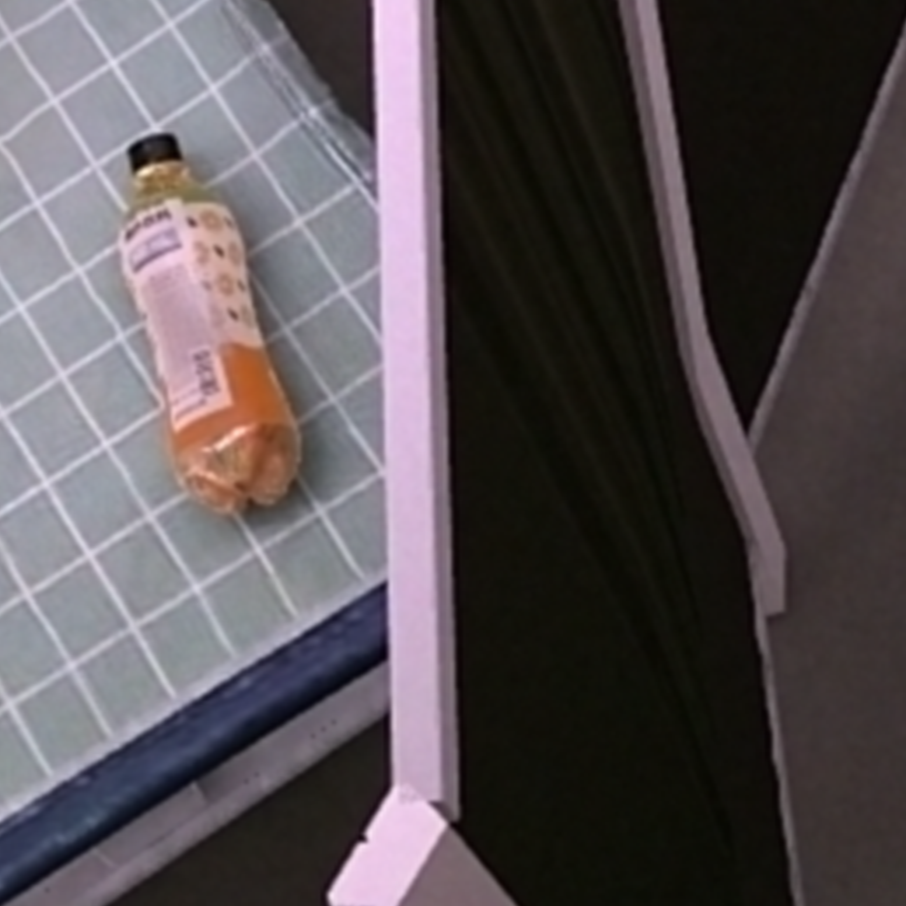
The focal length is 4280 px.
Operator: the orange drink bottle at (x=201, y=390) how wide
(Unit: meters)
Robot: 0.06
Operator: Tell me how far into the scene the orange drink bottle at (x=201, y=390) sits, measured from the camera. (Unit: meters)
Robot: 2.26
